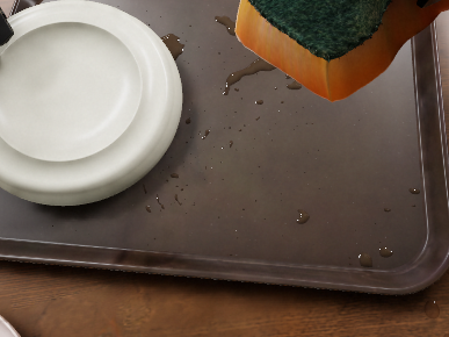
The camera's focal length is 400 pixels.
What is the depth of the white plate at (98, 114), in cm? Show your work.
Real span ≈ 17.4 cm
Opposite edges: (69, 0), (69, 205)
Span in pixels = 205 - 0 = 205 px
Depth = focal length · real span / span in pixels = 400 · 17.4 / 205 = 34.0 cm
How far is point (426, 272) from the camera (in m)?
0.28
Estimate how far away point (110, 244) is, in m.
0.32
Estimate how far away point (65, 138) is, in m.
0.32
